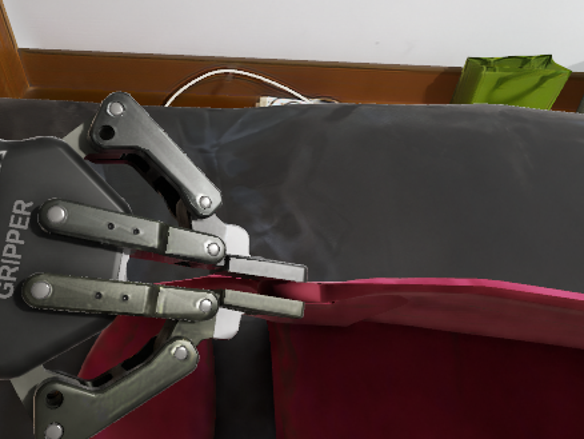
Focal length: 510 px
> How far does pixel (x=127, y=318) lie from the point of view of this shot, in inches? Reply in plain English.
The depth is 16.3 in.
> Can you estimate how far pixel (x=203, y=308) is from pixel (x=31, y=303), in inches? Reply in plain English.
Roughly 2.3 in in a straight line.
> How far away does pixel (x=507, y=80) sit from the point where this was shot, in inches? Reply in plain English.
Roughly 67.6 in.
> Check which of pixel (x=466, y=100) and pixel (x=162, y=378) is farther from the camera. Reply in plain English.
I'd go with pixel (x=466, y=100).
